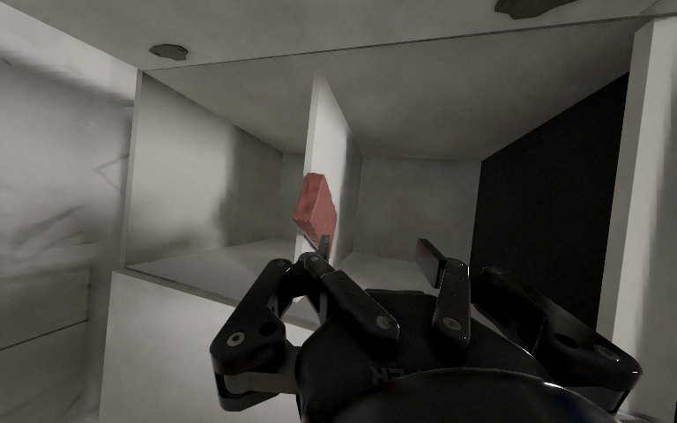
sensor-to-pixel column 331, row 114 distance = 34.6 centimetres
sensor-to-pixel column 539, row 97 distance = 29.3 centimetres
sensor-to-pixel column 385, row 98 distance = 34.0 centimetres
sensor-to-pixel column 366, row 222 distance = 70.0 centimetres
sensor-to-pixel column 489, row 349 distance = 6.8 centimetres
